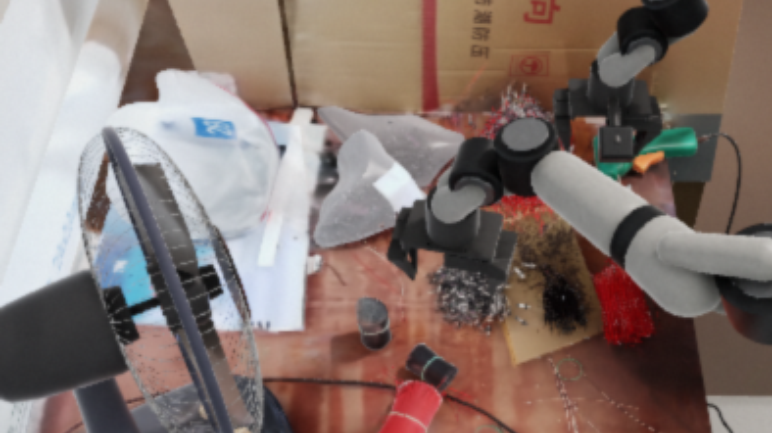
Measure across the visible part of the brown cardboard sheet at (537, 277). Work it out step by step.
Real size ~ 10.9 cm
Endpoints: (511, 284), (585, 265)
Size in pixels = sqrt((585 - 511)**2 + (284 - 265)**2) = 76 px
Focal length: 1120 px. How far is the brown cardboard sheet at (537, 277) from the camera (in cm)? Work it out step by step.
Depth = focal length * real size / size in pixels = 1120 * 10.9 / 76 = 160.6 cm
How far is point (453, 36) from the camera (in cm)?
166.2
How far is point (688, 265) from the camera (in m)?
0.942
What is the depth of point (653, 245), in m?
0.971
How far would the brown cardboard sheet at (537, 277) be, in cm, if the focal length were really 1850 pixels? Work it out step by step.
Depth = focal length * real size / size in pixels = 1850 * 10.9 / 76 = 265.3 cm
